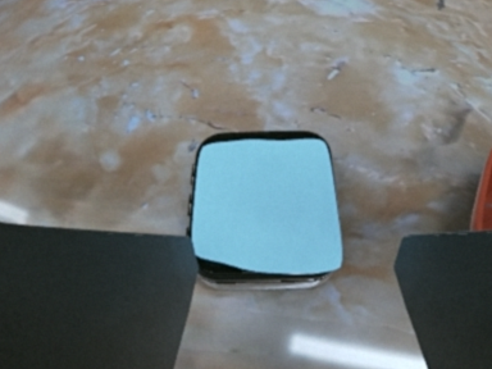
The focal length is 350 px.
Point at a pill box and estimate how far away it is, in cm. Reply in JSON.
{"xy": [281, 222], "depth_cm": 14.3}
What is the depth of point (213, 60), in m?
0.216
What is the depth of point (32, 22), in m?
0.260
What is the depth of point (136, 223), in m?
0.168
